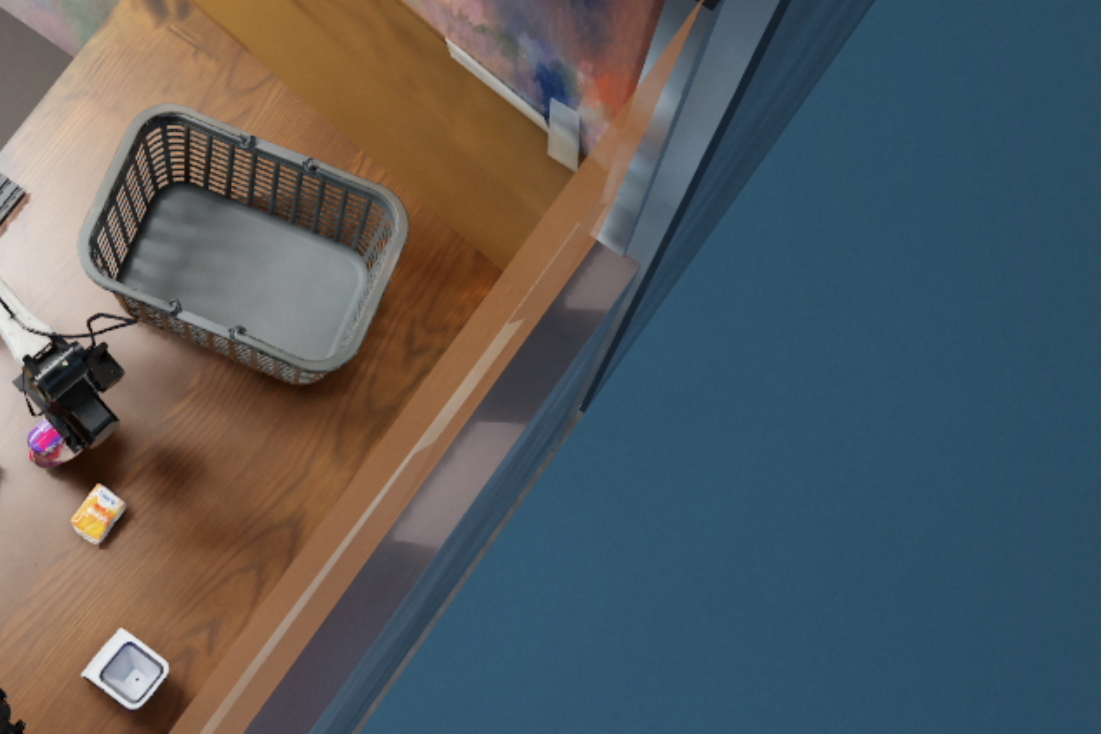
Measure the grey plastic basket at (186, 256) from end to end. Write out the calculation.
Physical size ≈ 43.9 cm
Edge pixels: (100, 186), (379, 302)
Size in the image = √((379 − 100)² + (302 − 186)²) = 302 px
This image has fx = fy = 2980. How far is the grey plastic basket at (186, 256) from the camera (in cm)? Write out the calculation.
Depth = focal length × physical size ÷ size in the image = 2980 × 43.9 ÷ 302 = 433.2 cm
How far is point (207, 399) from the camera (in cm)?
452.9
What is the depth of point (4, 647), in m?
4.406
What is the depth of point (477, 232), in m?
4.551
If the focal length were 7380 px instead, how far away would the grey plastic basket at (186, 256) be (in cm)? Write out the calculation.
Depth = focal length × physical size ÷ size in the image = 7380 × 43.9 ÷ 302 = 1072.8 cm
